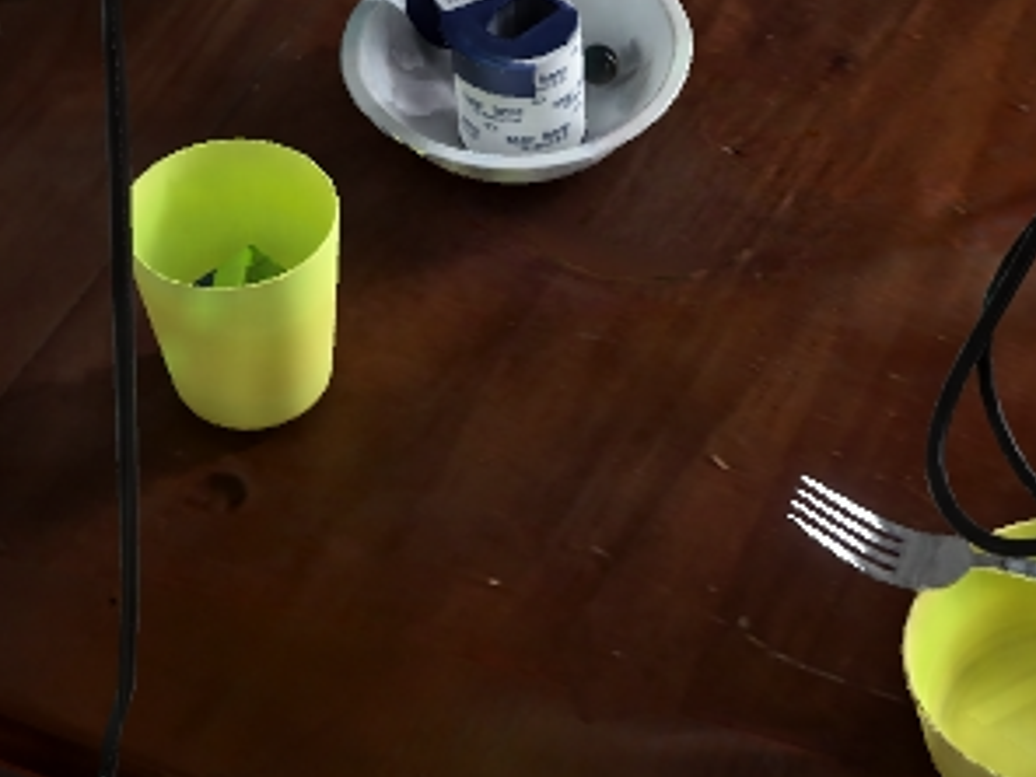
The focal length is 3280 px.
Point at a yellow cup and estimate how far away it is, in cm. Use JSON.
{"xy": [264, 197], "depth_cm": 118.9}
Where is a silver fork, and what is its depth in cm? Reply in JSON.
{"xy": [922, 551], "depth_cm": 110.2}
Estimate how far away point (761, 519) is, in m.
1.175
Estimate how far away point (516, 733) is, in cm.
111.2
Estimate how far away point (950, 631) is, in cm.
111.3
